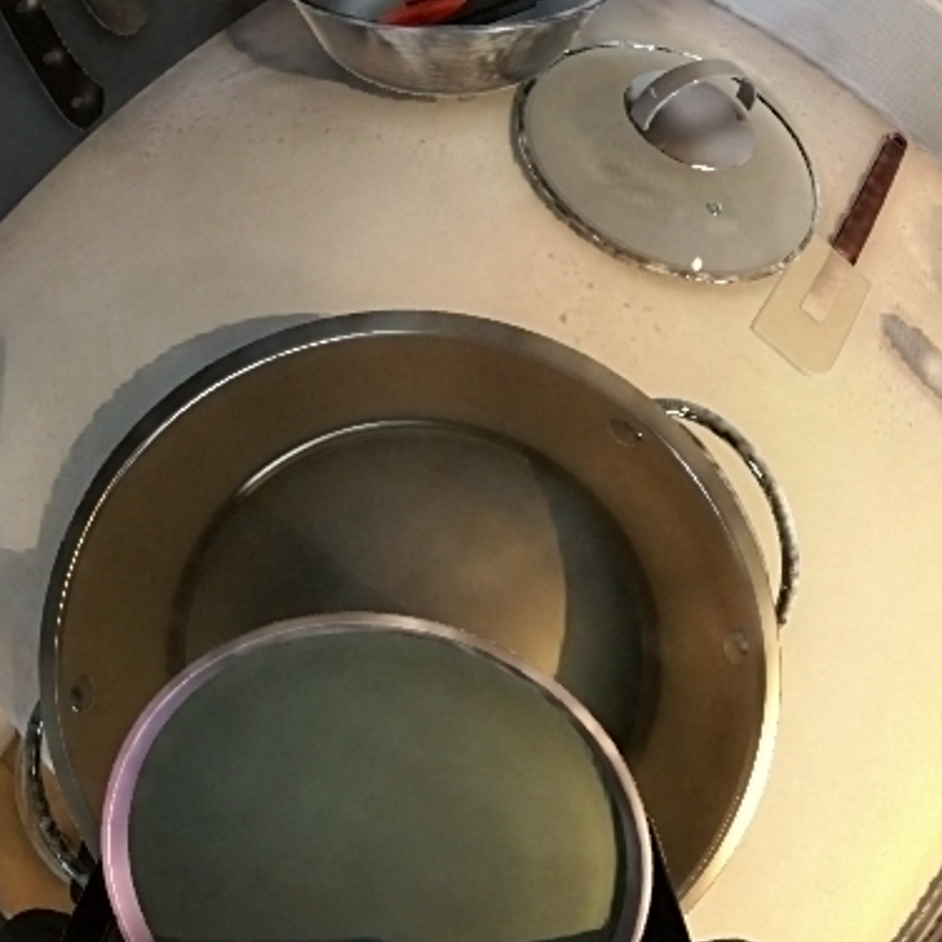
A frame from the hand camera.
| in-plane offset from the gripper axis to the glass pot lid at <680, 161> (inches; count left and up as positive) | [-5.0, +5.8] |
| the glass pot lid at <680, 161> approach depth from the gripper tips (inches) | 8.6 |
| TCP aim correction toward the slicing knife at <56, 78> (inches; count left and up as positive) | [+7.5, +8.1] |
